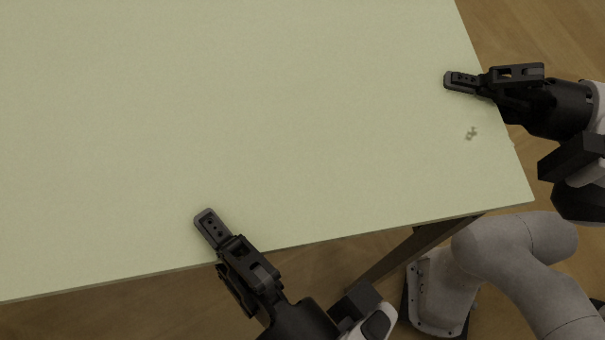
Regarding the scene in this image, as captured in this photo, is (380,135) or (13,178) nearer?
(13,178)

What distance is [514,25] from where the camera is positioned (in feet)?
5.676

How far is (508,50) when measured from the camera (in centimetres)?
168.0

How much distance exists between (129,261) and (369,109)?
11.94 inches

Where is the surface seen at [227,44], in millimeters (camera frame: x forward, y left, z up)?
(585, 86, 143)

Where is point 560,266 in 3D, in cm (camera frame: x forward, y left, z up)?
(141.0, -70.7, -26.6)

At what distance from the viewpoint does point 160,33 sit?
1.886 feet

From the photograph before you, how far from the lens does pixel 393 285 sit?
1301 mm

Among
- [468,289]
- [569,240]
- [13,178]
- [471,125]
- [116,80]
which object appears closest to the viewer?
[13,178]

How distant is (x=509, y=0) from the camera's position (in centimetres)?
177.1

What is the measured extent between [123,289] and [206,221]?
2.596 feet

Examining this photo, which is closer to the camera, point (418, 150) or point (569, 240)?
point (418, 150)

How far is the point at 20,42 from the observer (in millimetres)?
540

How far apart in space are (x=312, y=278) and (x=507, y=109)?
2.482ft

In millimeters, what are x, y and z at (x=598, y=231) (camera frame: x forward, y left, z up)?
(1477, -852, -178)

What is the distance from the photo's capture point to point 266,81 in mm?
576

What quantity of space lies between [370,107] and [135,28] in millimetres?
277

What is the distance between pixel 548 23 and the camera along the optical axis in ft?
5.786

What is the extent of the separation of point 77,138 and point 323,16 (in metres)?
0.315

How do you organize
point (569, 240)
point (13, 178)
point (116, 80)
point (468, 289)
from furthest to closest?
point (468, 289)
point (569, 240)
point (116, 80)
point (13, 178)

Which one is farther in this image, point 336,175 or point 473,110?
point 473,110

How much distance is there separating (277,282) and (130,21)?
33.3 cm

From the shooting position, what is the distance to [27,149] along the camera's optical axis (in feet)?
1.634
